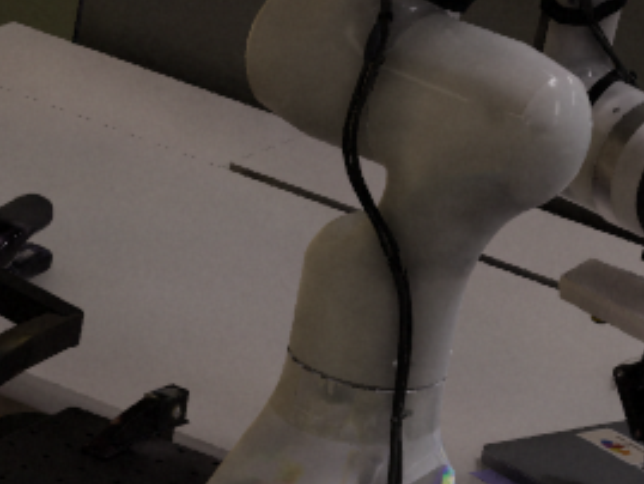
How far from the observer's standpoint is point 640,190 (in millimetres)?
3520

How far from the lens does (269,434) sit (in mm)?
3318

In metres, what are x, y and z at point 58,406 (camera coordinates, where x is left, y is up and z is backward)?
(0.200, -0.125, -3.778)

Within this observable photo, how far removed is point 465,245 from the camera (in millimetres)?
3273

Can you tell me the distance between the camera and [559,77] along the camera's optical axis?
322.1cm

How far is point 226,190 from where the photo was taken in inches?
169.37

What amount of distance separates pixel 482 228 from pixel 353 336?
116 mm

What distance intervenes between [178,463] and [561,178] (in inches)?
19.65

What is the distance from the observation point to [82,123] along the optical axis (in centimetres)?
440.3

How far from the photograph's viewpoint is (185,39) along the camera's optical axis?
4556 millimetres

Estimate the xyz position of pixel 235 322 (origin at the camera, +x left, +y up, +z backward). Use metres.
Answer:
(0.070, -0.065, -4.002)

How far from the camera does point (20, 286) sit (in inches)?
137.90

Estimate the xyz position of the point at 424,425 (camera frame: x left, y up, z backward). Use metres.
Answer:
(-0.069, -0.123, -3.334)

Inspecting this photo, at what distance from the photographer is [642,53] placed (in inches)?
170.15

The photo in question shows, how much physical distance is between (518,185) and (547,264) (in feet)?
3.46
